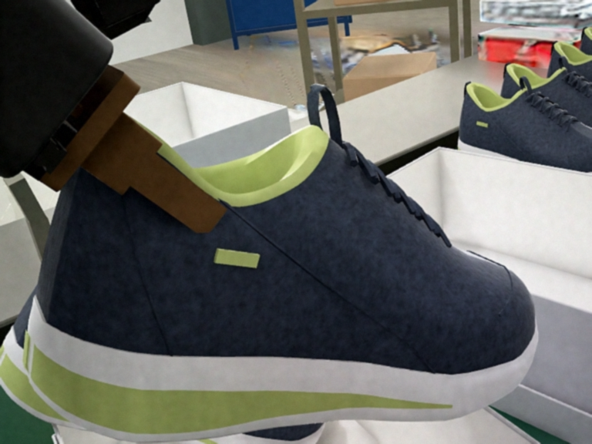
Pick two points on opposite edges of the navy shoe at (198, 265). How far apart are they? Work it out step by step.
Real size ≈ 18.2 cm
Edges: (38, 278), (455, 246)
Apparent size = √((455 − 38)² + (278 − 246)²) = 418 px
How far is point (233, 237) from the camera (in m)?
0.242
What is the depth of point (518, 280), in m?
0.347
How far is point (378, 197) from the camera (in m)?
0.287
